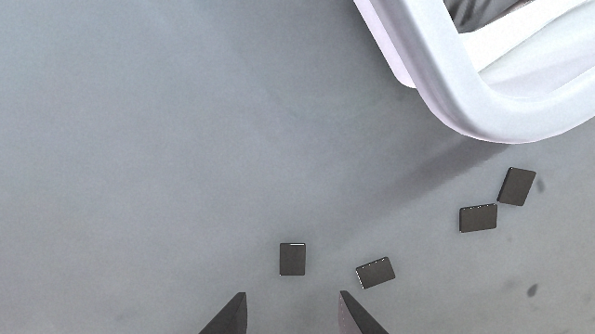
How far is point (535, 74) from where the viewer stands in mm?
70

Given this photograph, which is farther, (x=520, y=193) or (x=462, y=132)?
(x=520, y=193)

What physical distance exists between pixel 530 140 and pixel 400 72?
0.05m

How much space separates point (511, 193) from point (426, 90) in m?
0.11

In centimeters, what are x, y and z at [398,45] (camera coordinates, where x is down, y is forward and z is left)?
(-2.8, 6.0, -2.4)

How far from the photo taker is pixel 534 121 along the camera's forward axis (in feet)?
0.20

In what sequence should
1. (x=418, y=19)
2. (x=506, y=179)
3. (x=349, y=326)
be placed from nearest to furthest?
(x=418, y=19), (x=349, y=326), (x=506, y=179)

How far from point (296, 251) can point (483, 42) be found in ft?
0.39

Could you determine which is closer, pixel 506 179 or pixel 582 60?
pixel 582 60

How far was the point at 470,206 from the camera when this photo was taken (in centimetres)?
13.1

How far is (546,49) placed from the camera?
7.7 centimetres

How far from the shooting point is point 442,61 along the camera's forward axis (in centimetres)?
5.7

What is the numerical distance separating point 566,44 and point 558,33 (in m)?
0.01

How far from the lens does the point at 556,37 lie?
7.9cm

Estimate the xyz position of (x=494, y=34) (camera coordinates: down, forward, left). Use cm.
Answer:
(-4.9, 9.5, -7.2)

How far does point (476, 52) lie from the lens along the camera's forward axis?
0.09 meters

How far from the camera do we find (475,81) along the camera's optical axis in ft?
0.19
